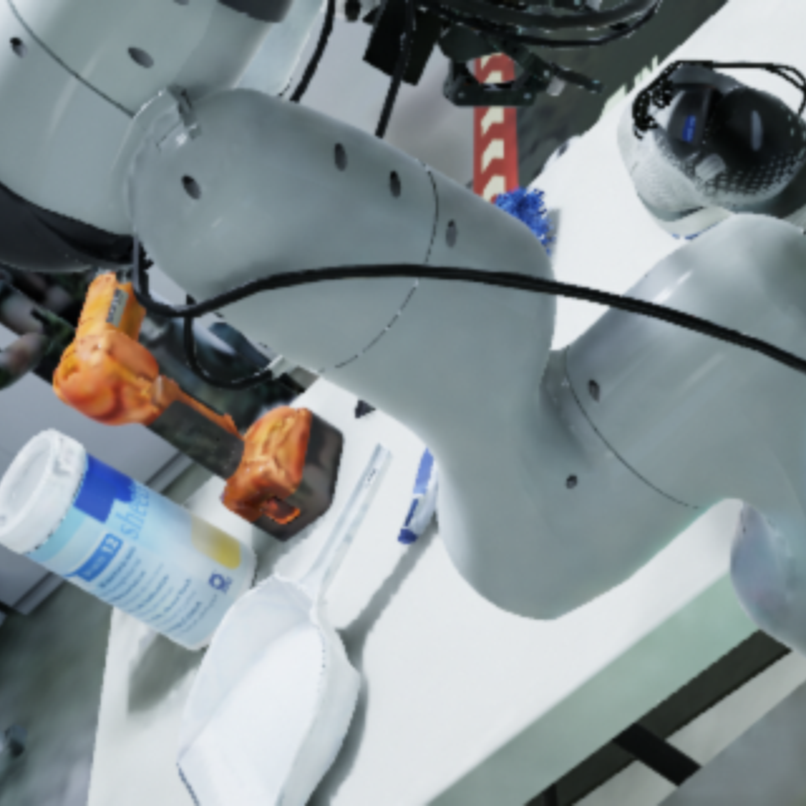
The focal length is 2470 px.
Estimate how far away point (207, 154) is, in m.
1.06
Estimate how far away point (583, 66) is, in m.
3.10
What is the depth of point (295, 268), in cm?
107.2
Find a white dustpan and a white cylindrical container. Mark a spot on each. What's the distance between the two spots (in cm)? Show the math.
White dustpan: at (293, 698), depth ~ 195.9 cm
White cylindrical container: at (197, 578), depth ~ 210.1 cm
Gap across the image ~ 12.7 cm
Depth gap = 210.1 - 195.9 = 14.2 cm
Straight-line distance = sqrt(gap across the image**2 + depth gap**2) = sqrt(12.7**2 + 14.2**2) = 19.1 cm
